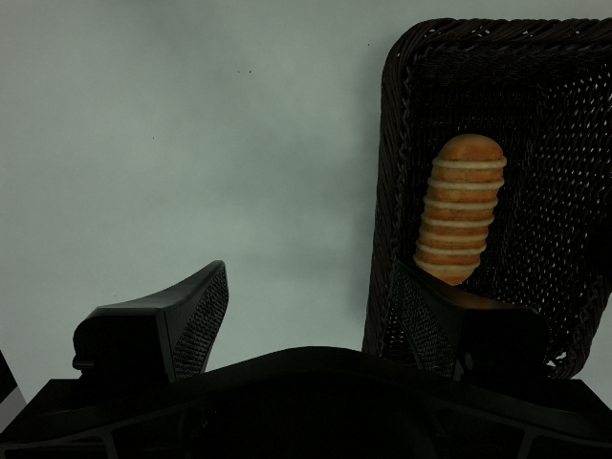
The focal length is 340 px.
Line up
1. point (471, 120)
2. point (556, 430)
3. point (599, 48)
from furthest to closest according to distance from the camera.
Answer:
point (471, 120)
point (599, 48)
point (556, 430)

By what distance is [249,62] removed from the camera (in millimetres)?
298

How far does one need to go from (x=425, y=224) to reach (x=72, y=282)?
39.3 cm

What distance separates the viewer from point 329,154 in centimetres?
32.9

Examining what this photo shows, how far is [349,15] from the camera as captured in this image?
283 millimetres

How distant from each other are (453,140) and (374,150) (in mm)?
70

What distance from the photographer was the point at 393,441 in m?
0.059

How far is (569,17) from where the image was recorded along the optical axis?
11.12 inches

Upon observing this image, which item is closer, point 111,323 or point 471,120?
point 111,323

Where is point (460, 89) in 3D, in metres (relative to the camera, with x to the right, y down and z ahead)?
(0.135, -0.123, 0.299)

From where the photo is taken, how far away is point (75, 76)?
0.994ft

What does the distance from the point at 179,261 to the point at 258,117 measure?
18.1 cm

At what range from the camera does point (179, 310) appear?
0.104 m

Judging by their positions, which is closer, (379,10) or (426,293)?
(426,293)

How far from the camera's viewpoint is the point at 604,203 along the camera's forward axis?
264 mm

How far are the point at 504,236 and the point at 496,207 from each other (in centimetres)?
3.2

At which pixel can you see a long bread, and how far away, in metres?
[468, 185], 0.291 metres

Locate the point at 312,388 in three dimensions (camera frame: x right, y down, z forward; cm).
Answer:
(0.1, 3.1, 6.6)
